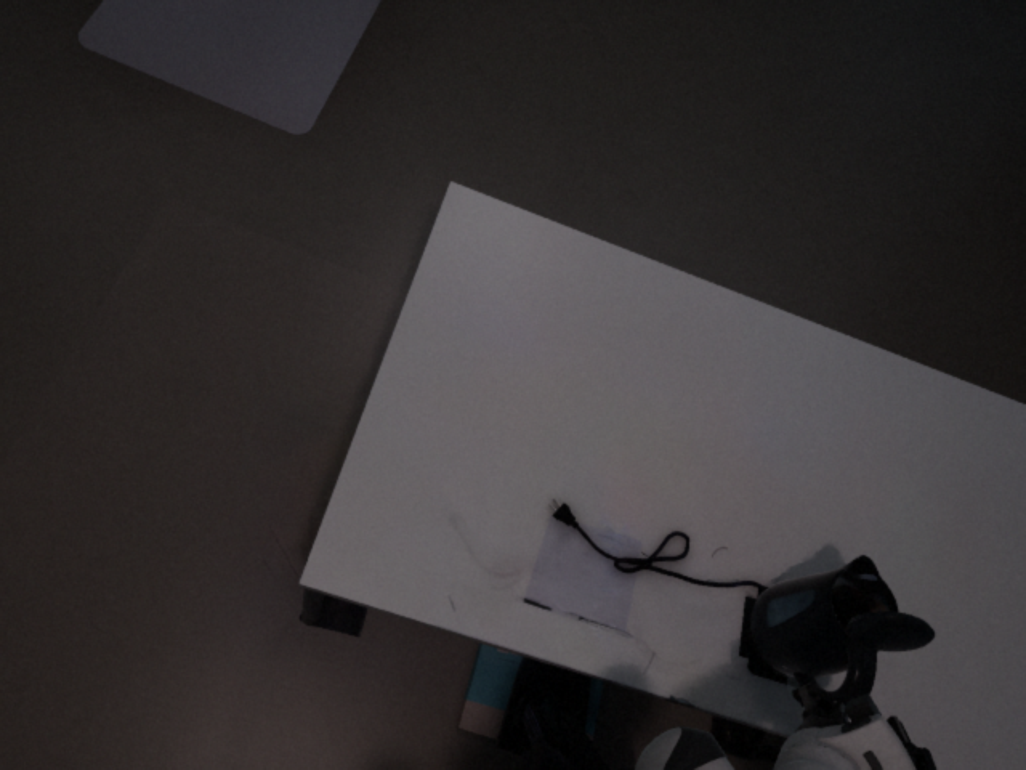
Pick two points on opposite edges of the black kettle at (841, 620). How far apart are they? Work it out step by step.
Real size ≈ 21.9 cm
Edges: (782, 672), (886, 582)
Apparent size = √((886 − 782)² + (672 − 582)²) = 138 px
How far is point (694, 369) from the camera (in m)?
1.497
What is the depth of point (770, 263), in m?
2.652
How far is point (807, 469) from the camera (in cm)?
147.9
